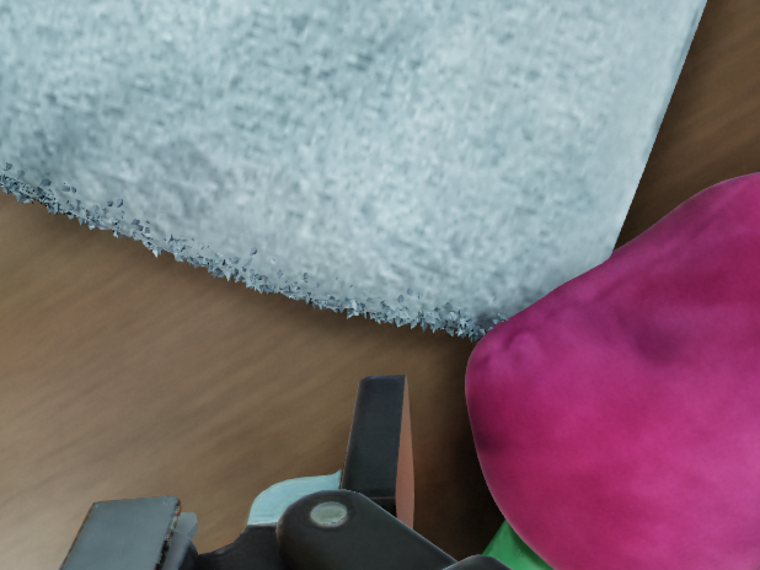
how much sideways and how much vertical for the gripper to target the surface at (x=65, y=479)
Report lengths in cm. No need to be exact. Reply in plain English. To point right at the surface at (x=65, y=479), I need to shift 10 centimetres to the left and 2 centimetres down.
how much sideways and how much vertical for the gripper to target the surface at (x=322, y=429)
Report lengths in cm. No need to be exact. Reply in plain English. To point right at the surface at (x=322, y=429), I need to shift 6 centimetres to the left and 1 centimetre down.
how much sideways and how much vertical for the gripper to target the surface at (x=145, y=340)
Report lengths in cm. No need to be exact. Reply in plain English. To point right at the surface at (x=145, y=340), I need to shift 9 centimetres to the left and 0 centimetres up.
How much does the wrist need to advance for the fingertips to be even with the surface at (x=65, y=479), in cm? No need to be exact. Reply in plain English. Counting only the direction the gripper points, the surface at (x=65, y=479) is ahead of the jaw tips by 1 centimetre.
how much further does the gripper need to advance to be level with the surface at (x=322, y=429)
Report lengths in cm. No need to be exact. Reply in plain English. The remaining forward travel before the fingers are even with the surface at (x=322, y=429) is 1 centimetre.
